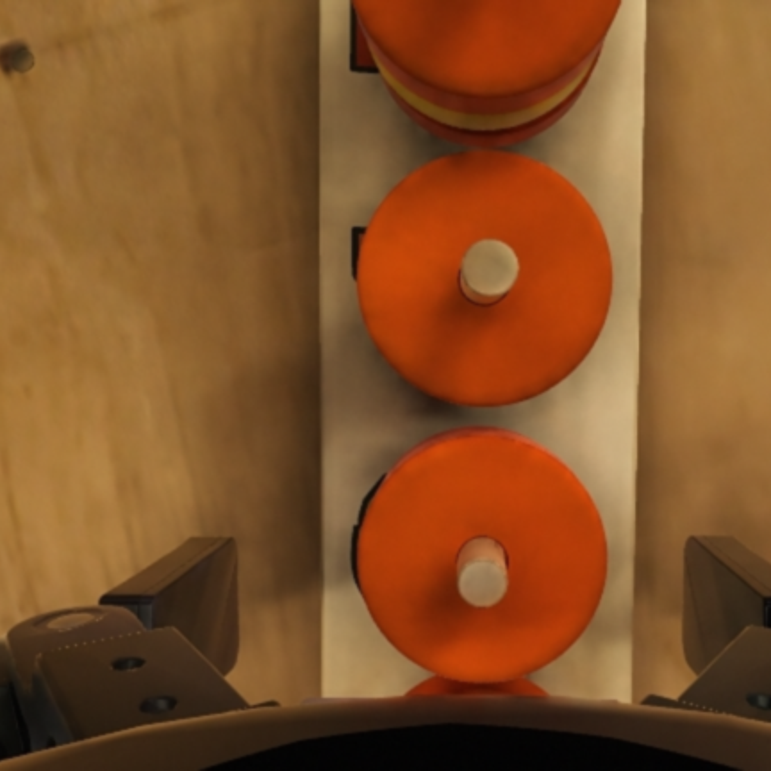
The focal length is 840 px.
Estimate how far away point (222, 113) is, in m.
0.150
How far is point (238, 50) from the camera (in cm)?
14.9
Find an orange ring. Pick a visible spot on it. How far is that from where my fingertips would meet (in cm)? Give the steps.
Where the fingertips would meet: at (465, 574), depth ≈ 15.1 cm
Orange ring: at (407, 279), depth ≈ 11.9 cm
Ahead = object depth - fingertip depth = 11.9 - 15.1 = -3.2 cm
Right of the fingertips ≈ -0.8 cm
Down from the fingertips ≈ -4.9 cm
Total distance = √(ahead² + right² + down²) = √((-3.2)² + (-0.8)² + (-4.9)²) = 5.9 cm
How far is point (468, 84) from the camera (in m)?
0.107
